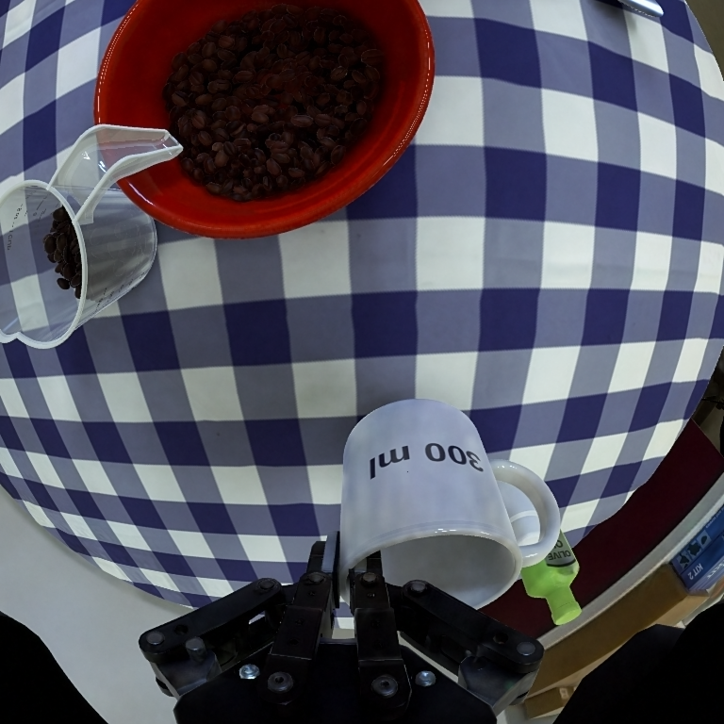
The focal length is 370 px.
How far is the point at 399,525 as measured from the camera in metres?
0.128

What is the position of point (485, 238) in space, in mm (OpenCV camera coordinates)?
(74, -74, 204)

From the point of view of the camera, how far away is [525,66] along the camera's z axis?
15.7 cm

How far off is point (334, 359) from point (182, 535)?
254 mm

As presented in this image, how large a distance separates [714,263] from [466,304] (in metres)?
0.243

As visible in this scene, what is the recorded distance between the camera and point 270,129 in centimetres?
16.3

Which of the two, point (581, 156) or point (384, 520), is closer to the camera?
point (384, 520)

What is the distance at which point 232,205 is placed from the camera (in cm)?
16.8

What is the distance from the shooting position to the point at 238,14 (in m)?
0.133

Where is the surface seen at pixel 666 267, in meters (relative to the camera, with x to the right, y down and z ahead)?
(0.235, -0.073, 0.208)

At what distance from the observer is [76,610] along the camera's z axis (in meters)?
0.364

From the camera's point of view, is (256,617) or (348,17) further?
(256,617)

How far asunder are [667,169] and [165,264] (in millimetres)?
360

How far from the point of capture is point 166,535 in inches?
12.37

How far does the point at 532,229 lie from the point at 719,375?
56.89 inches

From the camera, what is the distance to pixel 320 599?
11.0 centimetres

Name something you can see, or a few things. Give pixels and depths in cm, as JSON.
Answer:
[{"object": "white mug", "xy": [406, 447], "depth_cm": 16.7}, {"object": "clear container", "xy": [39, 311], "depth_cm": 15.1}]

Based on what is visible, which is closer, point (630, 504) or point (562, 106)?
point (562, 106)
